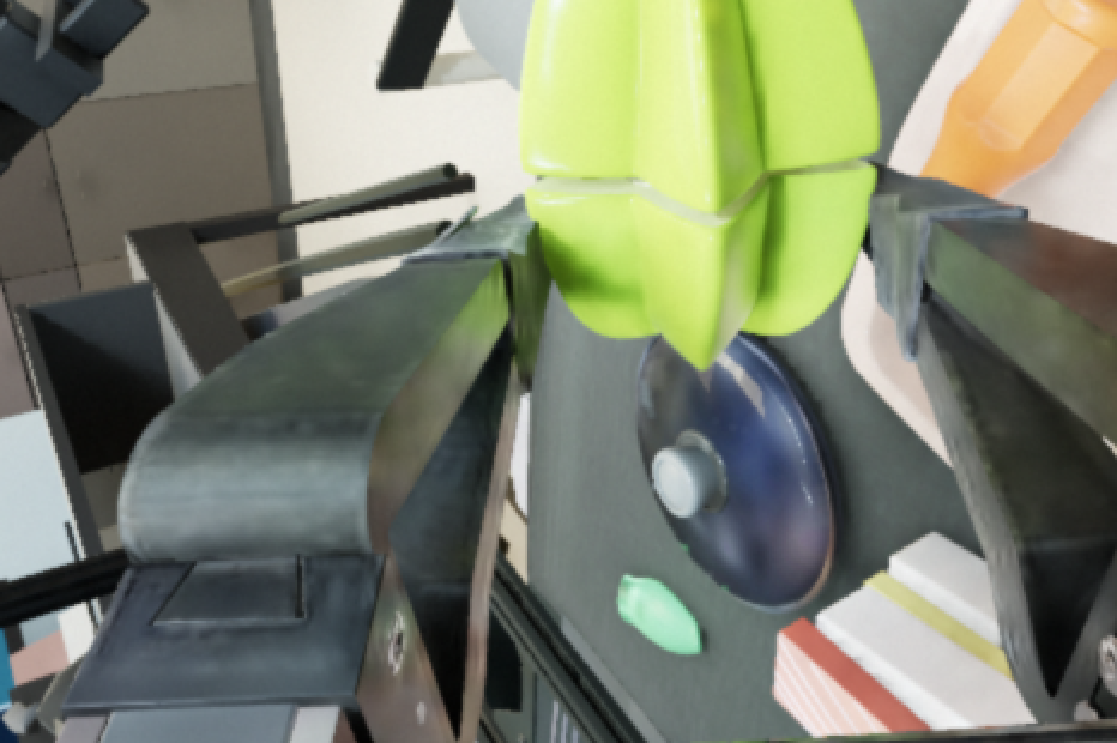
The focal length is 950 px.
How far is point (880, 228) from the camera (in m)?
0.138
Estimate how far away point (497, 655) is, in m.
0.814
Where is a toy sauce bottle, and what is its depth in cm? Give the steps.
Location: (1017, 113)
Opposite edges: (988, 49), (1085, 116)
Span in the image = √((1085 - 988)² + (116 - 49)²) = 118 px
Physical span ≈ 2.6 cm
Depth = focal length × physical span / span in the image = 950 × 2.6 / 118 = 20.9 cm
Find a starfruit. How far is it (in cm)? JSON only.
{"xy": [653, 10], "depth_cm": 11.9}
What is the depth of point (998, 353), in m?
0.124
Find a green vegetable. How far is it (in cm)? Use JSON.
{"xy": [677, 621], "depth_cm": 43.5}
